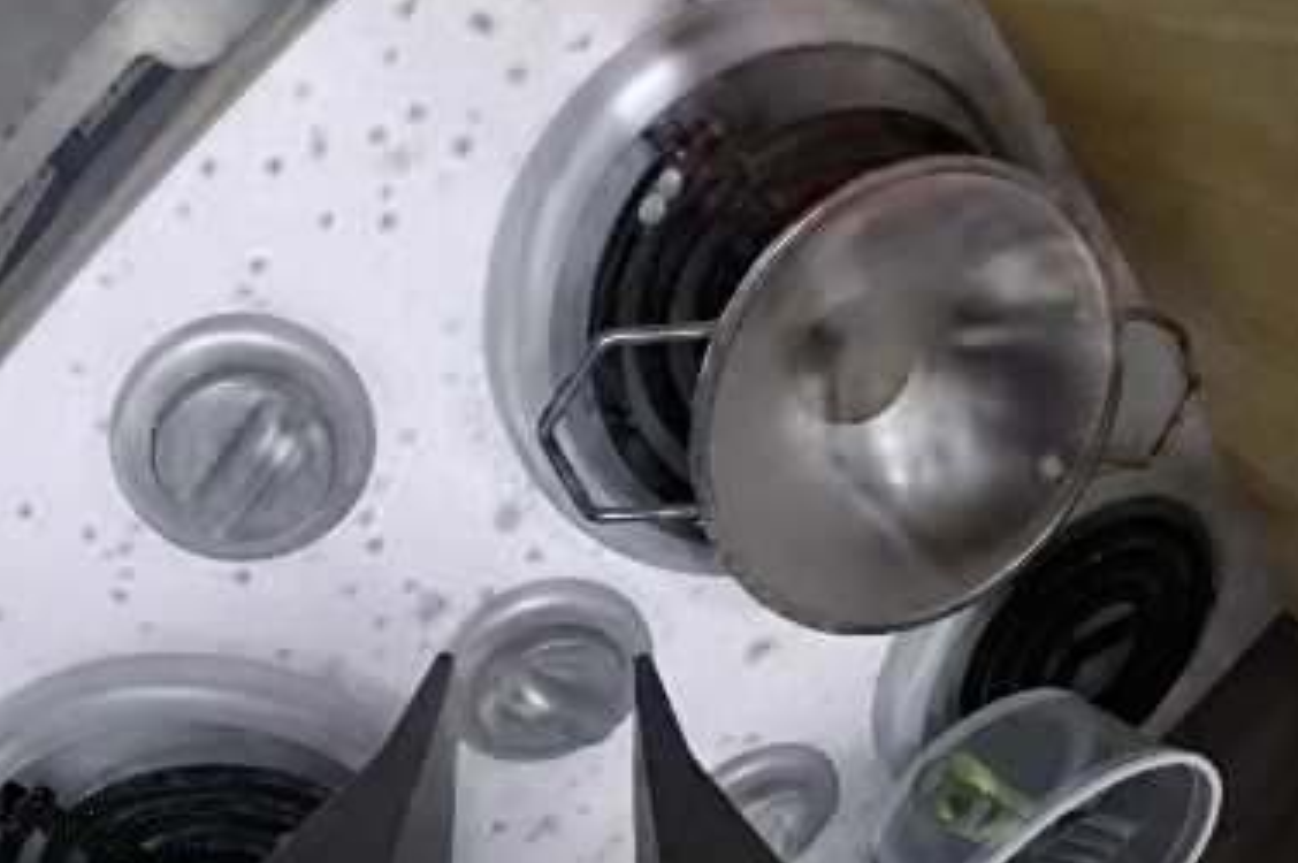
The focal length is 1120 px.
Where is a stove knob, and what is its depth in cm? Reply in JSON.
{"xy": [257, 474], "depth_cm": 19.8}
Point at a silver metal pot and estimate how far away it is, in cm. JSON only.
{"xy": [937, 357], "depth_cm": 23.6}
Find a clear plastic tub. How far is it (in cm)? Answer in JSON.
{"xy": [947, 837], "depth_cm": 26.4}
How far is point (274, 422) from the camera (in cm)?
19.8
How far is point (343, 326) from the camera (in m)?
0.21
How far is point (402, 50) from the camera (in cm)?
19.8
